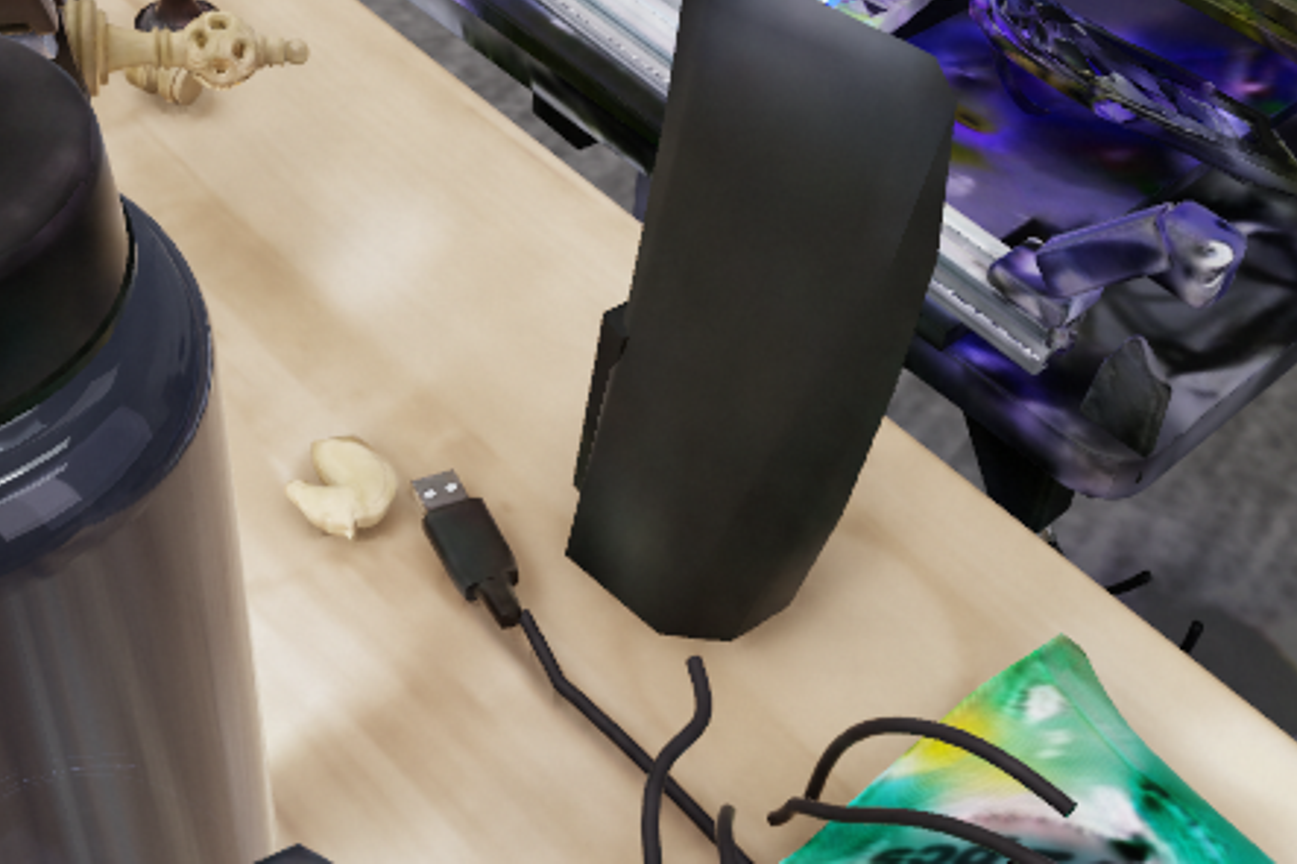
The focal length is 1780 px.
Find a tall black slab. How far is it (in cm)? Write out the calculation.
Location: (698, 473)
Endpoints: (632, 280), (907, 345)
Apparent size = √((907 − 632)² + (345 − 280)²) = 283 px
Real size ≈ 6.4 cm
Depth = focal length × real size / apparent size = 1780 × 6.4 / 283 = 40.3 cm
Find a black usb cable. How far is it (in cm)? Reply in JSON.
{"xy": [941, 824], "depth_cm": 34.3}
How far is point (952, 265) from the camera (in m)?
0.70
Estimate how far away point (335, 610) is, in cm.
43.8
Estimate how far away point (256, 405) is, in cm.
48.5
